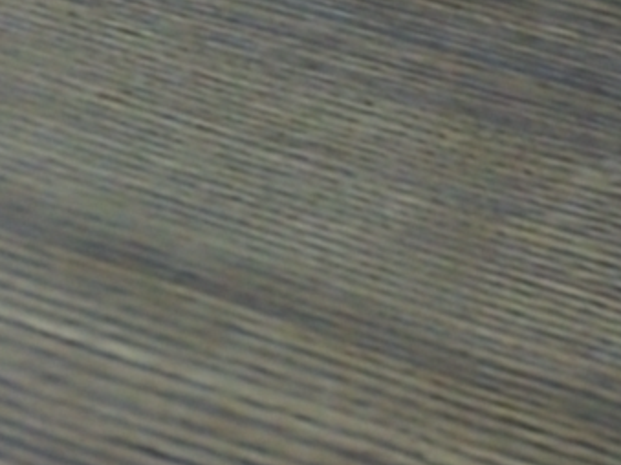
Q1. Is the point at (x=160, y=315) at a shallower depth than the point at (x=585, y=59)? Return a boolean.
A1. True

Q2. What's the z-distance of the point at (x=546, y=149) from the camera? No need to be exact.
A2. About 0.20 m.

Q3. Estimate the true distance between the point at (x=295, y=237) and the point at (x=585, y=59). No need to be exact.
A3. The distance is about 0.07 m.

Q4. Tell me the distance between the point at (x=546, y=149) and the point at (x=160, y=315). No need to be exact.
A4. My estimate is 0.08 m.

Q5. Between the point at (x=576, y=140) and the point at (x=261, y=154), how far is it? No need to be exact.
A5. Around 0.06 m, point to point.

